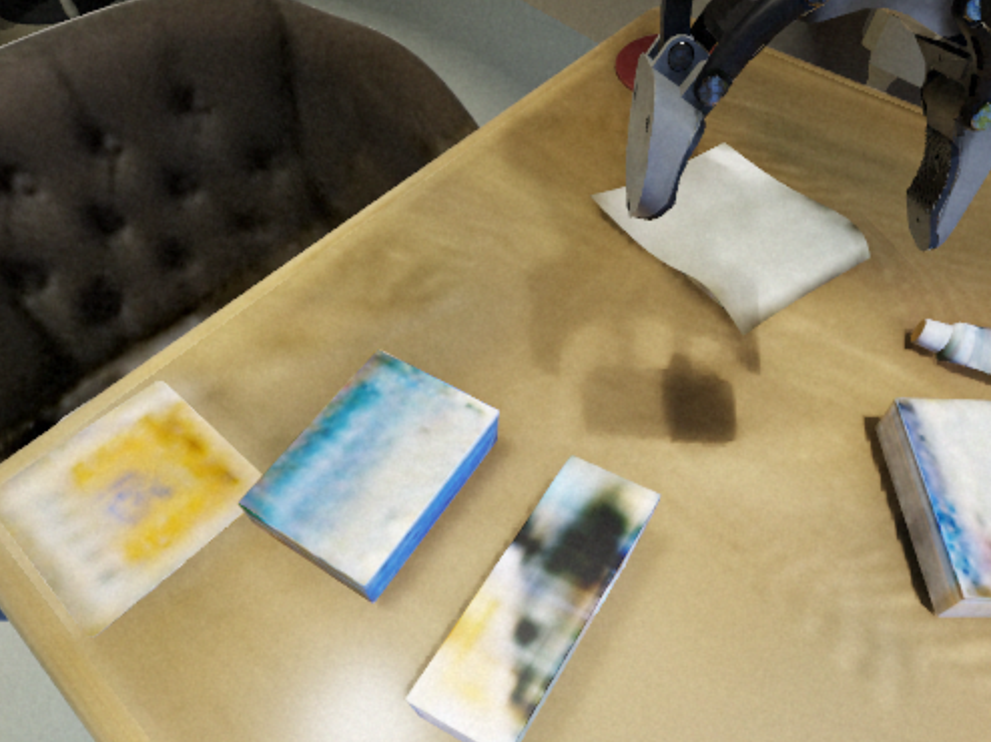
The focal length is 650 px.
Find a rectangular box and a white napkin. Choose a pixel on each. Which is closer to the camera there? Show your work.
Rectangular box: pixel (524, 640), depth: about 24.5 cm
White napkin: pixel (725, 205), depth: about 41.3 cm
Depths: 24.5 < 41.3
Closer: rectangular box
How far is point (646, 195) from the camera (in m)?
0.205
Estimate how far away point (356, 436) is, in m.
0.309
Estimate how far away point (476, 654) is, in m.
0.243
